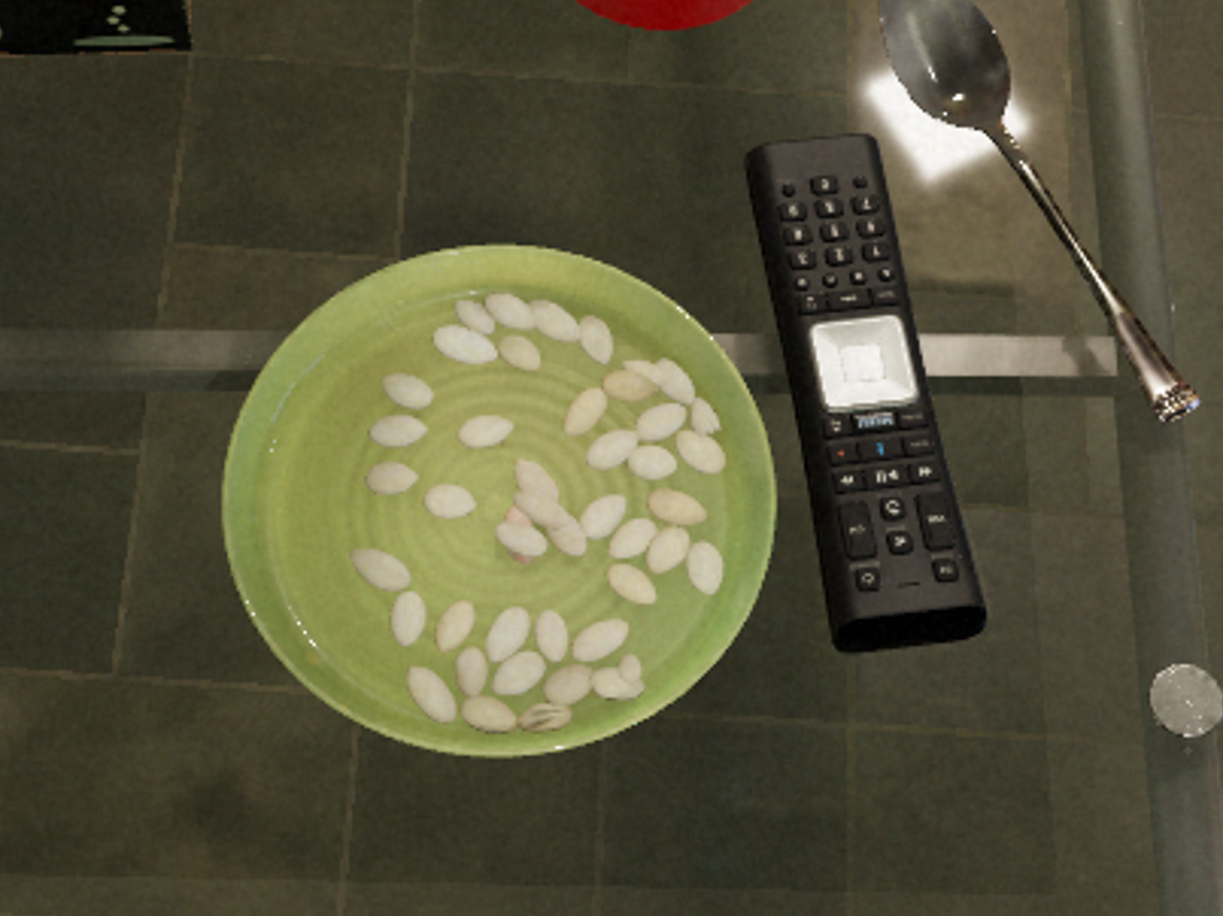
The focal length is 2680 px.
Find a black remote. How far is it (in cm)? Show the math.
Location: (814, 195)
Endpoints: (792, 405), (928, 379)
Apparent span = √((928 - 792)² + (405 - 379)²) = 138 px
Real span ≈ 4.7 cm
Distance from the camera = focal length · real span / apparent span = 2680 · 4.7 / 138 = 91.3 cm
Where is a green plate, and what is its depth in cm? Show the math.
Location: (286, 589)
Endpoints: (221, 500), (776, 500)
Apparent span = 776 - 221 = 555 px
Real span ≈ 18.7 cm
Distance from the camera = focal length · real span / apparent span = 2680 · 18.7 / 555 = 90.3 cm
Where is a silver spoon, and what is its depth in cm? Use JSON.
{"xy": [945, 59], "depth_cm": 100.0}
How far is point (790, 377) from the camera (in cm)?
92.7
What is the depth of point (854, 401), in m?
0.909
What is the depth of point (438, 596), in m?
0.897
